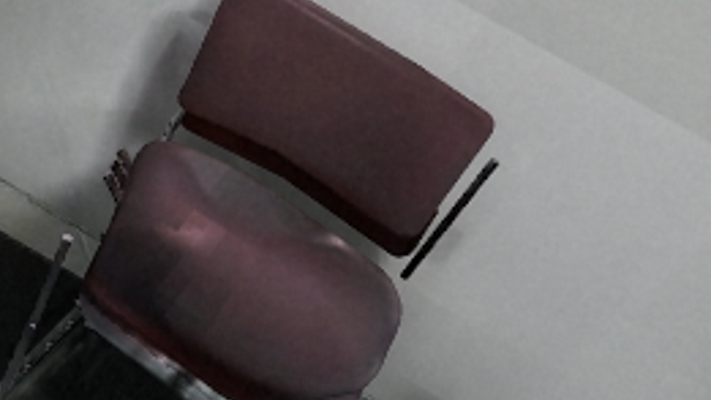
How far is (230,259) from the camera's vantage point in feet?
5.504

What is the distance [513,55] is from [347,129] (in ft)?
0.983

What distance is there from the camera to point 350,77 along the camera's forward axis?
1733 millimetres

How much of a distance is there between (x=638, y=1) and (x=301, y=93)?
0.527 metres

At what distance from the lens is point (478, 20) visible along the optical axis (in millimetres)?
1832

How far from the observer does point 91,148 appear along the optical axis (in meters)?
2.083

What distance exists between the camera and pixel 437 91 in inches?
67.62

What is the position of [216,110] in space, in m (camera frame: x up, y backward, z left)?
(0.151, -1.801, 0.234)

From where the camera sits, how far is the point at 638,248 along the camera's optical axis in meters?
1.966

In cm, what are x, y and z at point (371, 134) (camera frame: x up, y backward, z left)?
(10.4, -177.0, -2.2)

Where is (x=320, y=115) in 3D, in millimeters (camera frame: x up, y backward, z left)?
(136, -1771, 60)

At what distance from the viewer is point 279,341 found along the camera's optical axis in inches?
63.57

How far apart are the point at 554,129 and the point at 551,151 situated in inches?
1.57

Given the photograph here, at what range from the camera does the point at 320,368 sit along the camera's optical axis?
1.626m

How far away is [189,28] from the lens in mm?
1928
